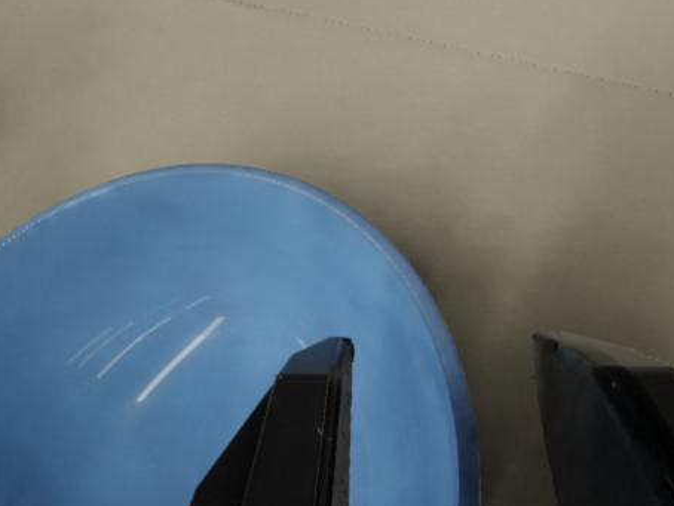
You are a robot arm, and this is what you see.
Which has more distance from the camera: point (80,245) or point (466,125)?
Point (466,125).
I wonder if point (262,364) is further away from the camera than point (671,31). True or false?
False.
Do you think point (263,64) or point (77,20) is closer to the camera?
Point (263,64).
